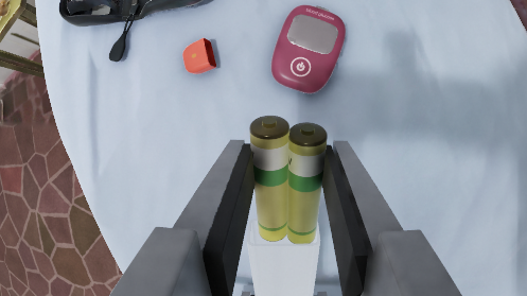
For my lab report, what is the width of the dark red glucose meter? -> 5.5 centimetres
